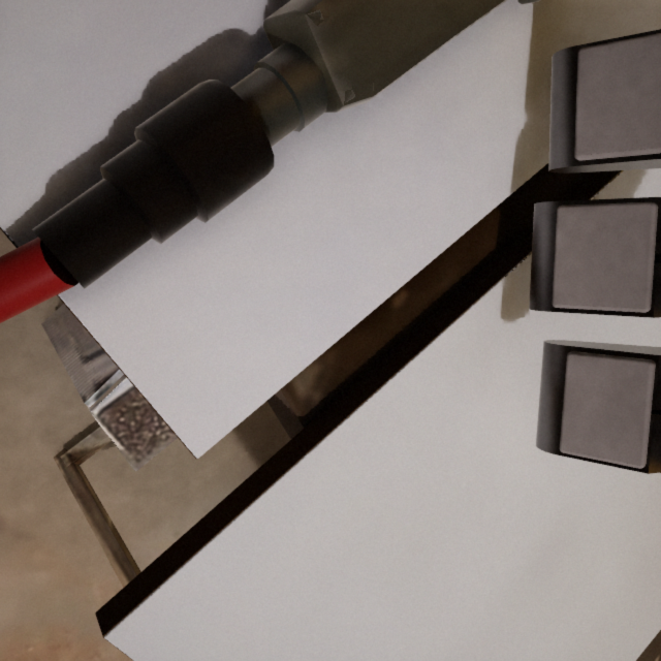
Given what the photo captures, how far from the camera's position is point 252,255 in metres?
0.149

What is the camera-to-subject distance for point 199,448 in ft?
0.512

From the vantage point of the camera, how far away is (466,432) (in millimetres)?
207

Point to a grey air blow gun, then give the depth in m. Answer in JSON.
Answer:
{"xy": [207, 122], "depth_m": 0.114}

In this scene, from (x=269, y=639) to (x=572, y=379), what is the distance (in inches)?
4.58

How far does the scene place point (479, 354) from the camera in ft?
0.656

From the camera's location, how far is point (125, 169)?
113 mm

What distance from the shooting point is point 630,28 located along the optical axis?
0.194 metres

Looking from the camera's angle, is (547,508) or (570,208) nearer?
(570,208)

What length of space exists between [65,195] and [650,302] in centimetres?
13.3

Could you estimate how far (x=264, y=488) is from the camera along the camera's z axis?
172 mm

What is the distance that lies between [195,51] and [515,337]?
5.22 inches

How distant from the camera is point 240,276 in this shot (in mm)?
148

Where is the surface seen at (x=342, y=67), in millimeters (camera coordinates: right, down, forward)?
(2, -52, 124)

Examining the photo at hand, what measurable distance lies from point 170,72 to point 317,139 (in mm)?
37

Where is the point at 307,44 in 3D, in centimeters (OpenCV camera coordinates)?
(-0.5, -5.6, 12.2)

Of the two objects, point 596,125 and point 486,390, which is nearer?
point 596,125

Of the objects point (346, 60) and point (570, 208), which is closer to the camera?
point (346, 60)
